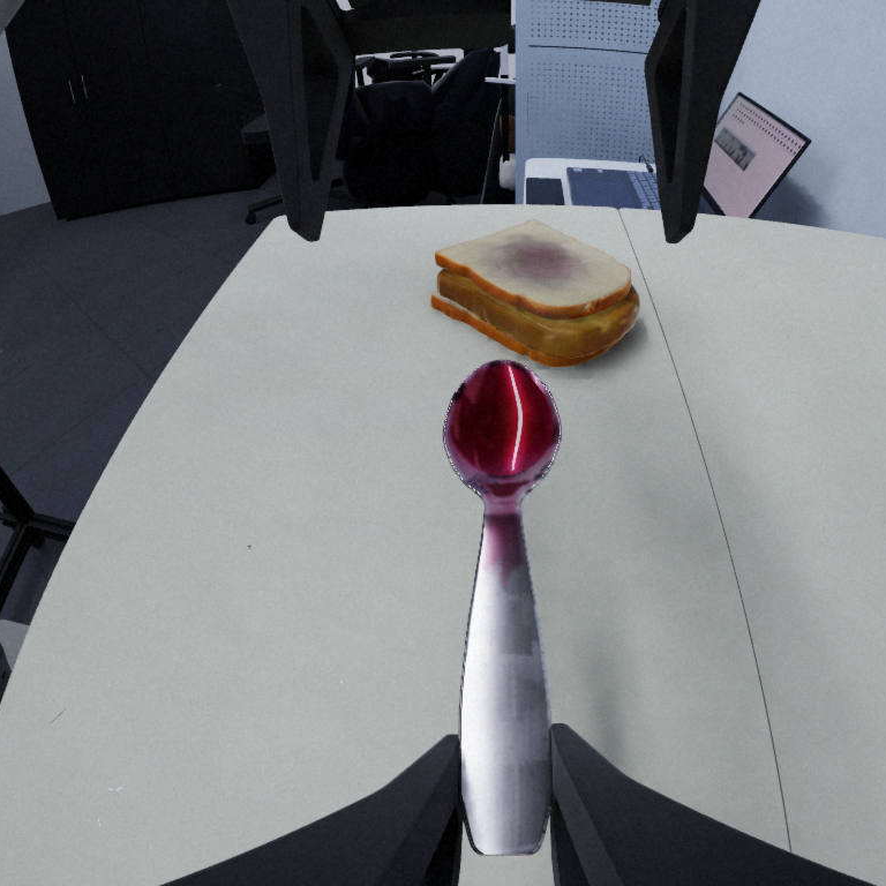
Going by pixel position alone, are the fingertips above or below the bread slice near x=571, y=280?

below

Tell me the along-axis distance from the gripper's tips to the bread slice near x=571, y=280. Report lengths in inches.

13.6

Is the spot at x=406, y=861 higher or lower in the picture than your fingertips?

lower

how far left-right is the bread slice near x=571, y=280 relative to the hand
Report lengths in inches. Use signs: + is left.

-1.7

